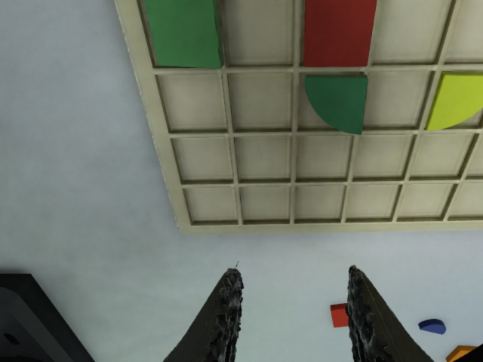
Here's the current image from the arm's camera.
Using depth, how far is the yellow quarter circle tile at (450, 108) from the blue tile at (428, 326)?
7.7 in.
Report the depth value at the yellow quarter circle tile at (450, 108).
5.5 in.
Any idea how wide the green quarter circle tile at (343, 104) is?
0.9 in.
